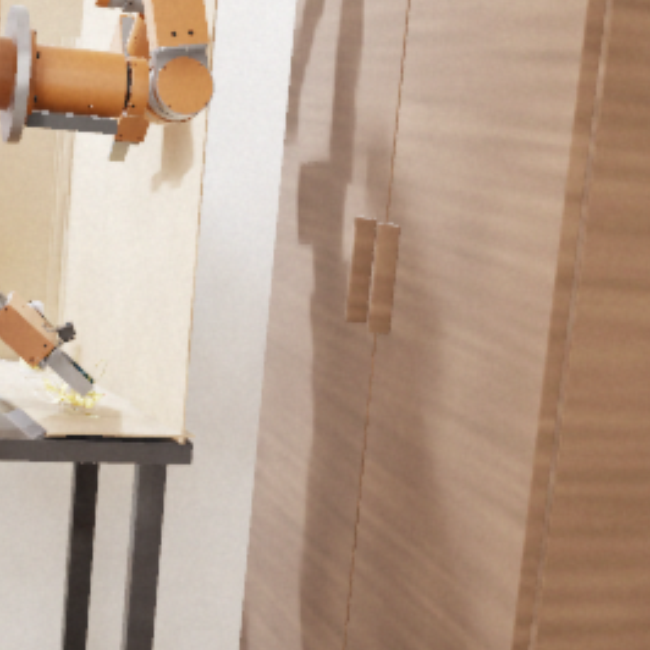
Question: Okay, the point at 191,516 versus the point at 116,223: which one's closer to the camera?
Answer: point at 116,223

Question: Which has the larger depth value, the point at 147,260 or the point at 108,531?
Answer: point at 108,531

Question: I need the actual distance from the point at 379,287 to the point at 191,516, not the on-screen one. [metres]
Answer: 1.50

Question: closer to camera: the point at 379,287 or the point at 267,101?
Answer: point at 379,287

